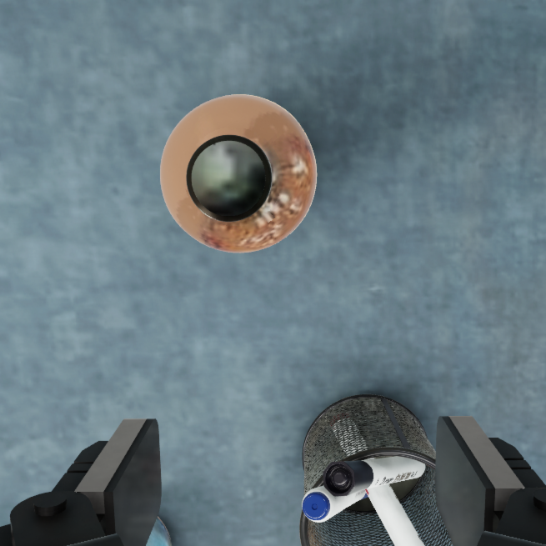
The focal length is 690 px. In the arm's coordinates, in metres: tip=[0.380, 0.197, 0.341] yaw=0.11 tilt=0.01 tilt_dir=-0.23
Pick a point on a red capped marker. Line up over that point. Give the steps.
Red capped marker: at (391, 518)
Where the gripper would land: (290, 266)
Error right in the picture ≈ 0.055 m
Error up in the picture ≈ -0.129 m
Picture right, in the arm's axes = (cos(yaw), sin(yaw)) = (cos(0.11), sin(0.11)) = (0.994, 0.110)
Picture up, in the arm's axes = (-sin(yaw), cos(yaw)) = (-0.110, 0.994)
Move = error right · picture right + error up · picture up = 0.055 · (0.994, 0.110) + (-0.129) · (-0.110, 0.994) = (0.069, -0.122) m
Goal = tip + move = (0.380, 0.197) + (0.069, -0.122) = (0.449, 0.075) m
Length of the move = √(0.069² + (-0.122)²) = 0.140 m
Lined up before moving (within 0.02 m)? 0.140 ≥ 0.02, so no
